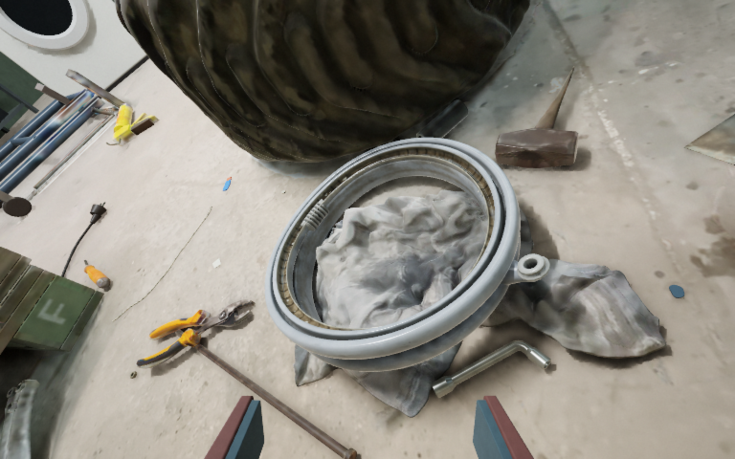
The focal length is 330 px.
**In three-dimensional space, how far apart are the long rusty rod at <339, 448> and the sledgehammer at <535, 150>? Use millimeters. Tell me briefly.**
428 mm

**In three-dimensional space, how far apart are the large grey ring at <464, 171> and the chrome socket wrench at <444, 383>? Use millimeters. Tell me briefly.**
252 mm

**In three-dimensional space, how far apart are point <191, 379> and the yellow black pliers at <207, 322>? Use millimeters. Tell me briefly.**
85 mm

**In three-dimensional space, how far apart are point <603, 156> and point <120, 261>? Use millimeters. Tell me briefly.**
1003 mm

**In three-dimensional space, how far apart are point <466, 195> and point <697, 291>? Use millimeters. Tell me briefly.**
253 mm

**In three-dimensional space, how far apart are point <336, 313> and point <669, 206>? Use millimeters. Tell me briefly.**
404 mm

